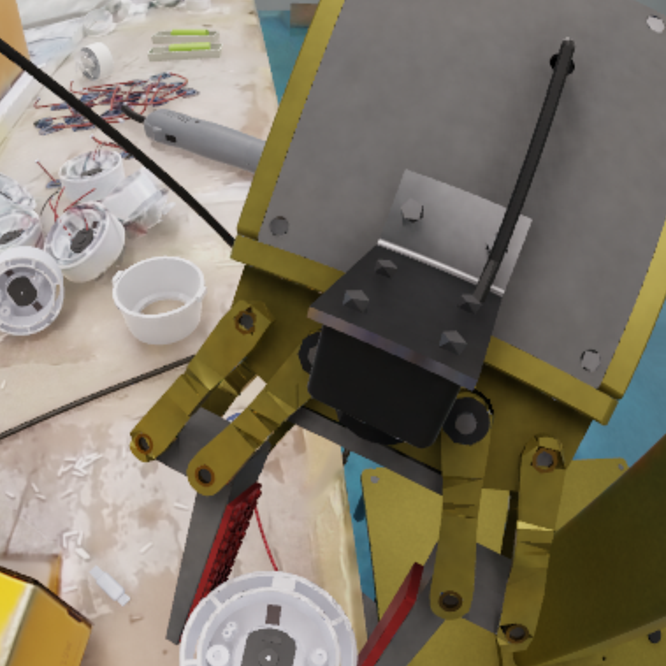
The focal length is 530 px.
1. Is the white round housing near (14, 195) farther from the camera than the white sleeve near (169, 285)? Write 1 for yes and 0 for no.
1
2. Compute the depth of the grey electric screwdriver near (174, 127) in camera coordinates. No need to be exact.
45 cm
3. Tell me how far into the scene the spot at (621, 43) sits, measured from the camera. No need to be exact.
9 cm
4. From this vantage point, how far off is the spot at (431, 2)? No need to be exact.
10 cm
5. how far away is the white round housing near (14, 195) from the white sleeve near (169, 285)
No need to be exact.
19 cm
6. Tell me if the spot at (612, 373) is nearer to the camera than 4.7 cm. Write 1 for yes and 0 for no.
0
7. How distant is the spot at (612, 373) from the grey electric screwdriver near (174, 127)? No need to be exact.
45 cm
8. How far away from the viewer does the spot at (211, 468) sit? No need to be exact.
13 cm
